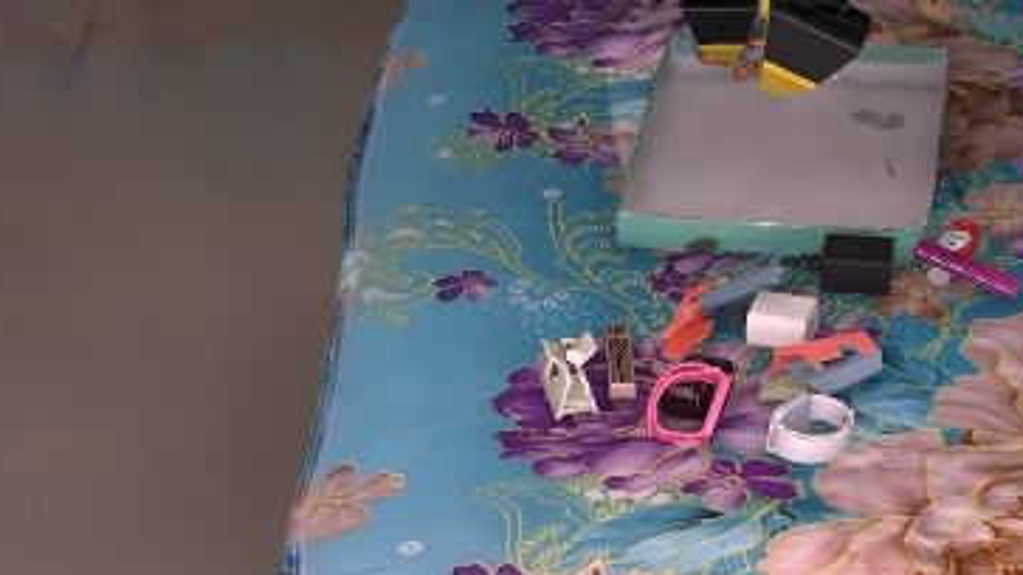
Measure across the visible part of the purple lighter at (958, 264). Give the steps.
True size ≈ 8.1 cm
Opposite edges: (916, 246), (1019, 291)
Size in the image = √((1019 - 916)² + (291 - 246)²) = 112 px
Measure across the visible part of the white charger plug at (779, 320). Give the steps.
True size ≈ 5.4 cm
Opposite edges: (741, 315), (816, 326)
Size in the image = √((816 - 741)² + (326 - 315)²) = 76 px
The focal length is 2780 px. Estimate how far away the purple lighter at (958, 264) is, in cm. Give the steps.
Distance = focal length · true size / size in the image = 2780 · 8.1 / 112 = 201.1 cm
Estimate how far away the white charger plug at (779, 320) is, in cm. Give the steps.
Distance = focal length · true size / size in the image = 2780 · 5.4 / 76 = 197.5 cm
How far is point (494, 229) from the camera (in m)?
2.15
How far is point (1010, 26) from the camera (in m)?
2.39
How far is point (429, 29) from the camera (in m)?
2.45
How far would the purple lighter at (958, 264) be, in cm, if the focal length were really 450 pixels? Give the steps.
Distance = focal length · true size / size in the image = 450 · 8.1 / 112 = 32.5 cm
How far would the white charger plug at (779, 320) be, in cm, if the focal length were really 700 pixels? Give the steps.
Distance = focal length · true size / size in the image = 700 · 5.4 / 76 = 49.7 cm
